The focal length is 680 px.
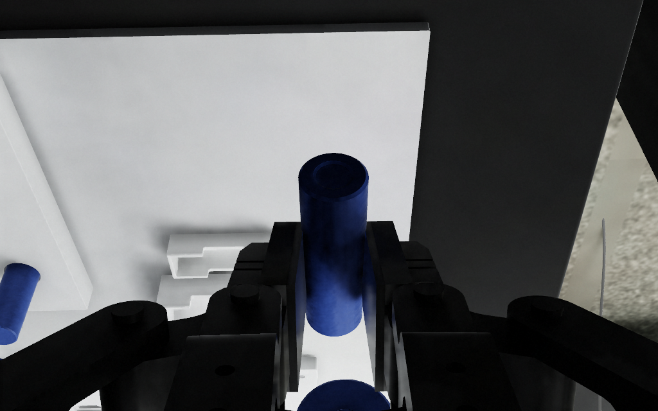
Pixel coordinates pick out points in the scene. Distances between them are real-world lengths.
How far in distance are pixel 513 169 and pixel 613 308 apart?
1519mm

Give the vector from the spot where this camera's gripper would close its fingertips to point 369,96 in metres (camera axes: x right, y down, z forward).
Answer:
(0.015, -0.059, 0.125)

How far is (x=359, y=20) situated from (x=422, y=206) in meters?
0.108

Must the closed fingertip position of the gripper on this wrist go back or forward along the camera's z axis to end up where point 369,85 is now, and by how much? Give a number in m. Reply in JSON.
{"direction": "forward", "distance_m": 0.121}

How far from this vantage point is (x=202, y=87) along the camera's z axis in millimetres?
274

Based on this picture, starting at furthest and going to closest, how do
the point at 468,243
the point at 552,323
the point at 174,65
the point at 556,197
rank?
the point at 468,243 → the point at 556,197 → the point at 174,65 → the point at 552,323

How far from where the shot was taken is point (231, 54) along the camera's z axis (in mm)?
263

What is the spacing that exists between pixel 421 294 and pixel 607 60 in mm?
202

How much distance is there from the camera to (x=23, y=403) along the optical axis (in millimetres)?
87

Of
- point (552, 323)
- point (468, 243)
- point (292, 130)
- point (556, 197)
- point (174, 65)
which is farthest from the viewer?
point (468, 243)

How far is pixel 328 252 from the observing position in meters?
0.145

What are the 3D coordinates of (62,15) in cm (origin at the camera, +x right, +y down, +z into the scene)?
(-10.0, -7.2, 25.7)

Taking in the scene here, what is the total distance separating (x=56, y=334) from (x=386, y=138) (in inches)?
8.18

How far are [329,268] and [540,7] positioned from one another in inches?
6.32

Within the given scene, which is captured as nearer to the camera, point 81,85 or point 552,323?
point 552,323

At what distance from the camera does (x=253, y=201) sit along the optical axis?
0.322 metres

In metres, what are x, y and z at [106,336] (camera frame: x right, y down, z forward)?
(-0.033, 0.020, 0.103)

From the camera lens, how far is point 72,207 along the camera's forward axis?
323mm

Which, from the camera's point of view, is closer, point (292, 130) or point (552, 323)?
point (552, 323)

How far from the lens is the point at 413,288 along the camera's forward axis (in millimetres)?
118

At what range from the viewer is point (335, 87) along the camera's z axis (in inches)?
10.82

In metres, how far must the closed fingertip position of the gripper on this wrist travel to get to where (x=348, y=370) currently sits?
0.294

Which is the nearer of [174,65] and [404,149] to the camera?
[174,65]

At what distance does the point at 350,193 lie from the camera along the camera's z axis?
134 mm

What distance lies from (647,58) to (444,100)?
1.427 ft

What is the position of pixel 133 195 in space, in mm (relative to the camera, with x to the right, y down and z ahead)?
(-91, -5, 318)

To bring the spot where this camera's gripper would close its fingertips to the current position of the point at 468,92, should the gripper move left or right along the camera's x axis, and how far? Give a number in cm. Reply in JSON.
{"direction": "right", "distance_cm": 5.7}
